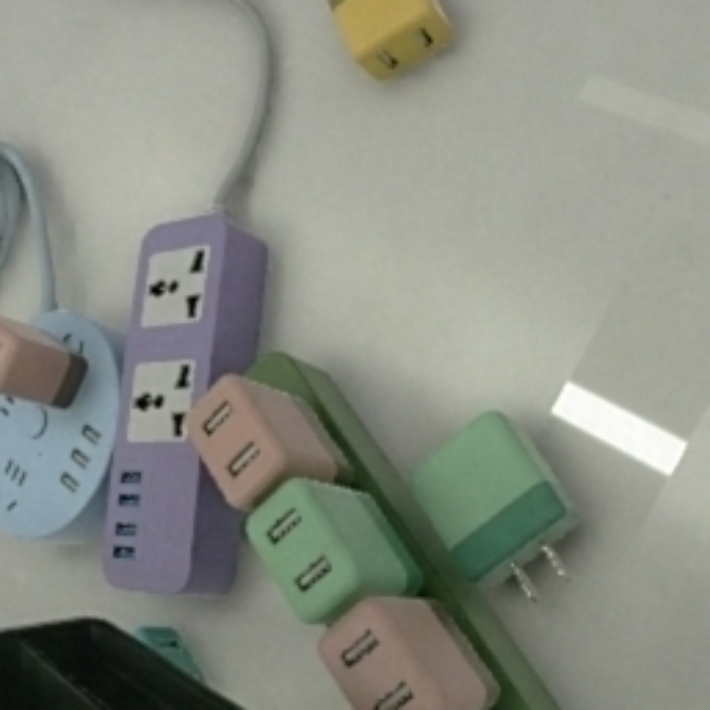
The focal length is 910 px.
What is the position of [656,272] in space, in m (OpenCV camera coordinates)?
(0.106, -0.031, 0.311)

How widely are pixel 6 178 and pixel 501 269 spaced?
12.40 inches

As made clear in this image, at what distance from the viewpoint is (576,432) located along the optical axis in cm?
31.1

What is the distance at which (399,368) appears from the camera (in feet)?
1.16

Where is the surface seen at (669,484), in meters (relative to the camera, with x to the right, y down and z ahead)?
(0.106, 0.042, 0.290)

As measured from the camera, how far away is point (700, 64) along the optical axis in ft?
1.05

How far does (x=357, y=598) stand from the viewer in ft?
0.85

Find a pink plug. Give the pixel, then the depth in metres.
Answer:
(233, 421), 0.288 metres

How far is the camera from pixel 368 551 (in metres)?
0.27

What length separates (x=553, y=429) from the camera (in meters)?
0.32

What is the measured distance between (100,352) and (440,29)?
0.666 ft

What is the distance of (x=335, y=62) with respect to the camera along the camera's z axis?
0.41 m

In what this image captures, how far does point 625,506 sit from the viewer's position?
0.29 meters

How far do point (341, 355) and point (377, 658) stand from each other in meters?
0.15
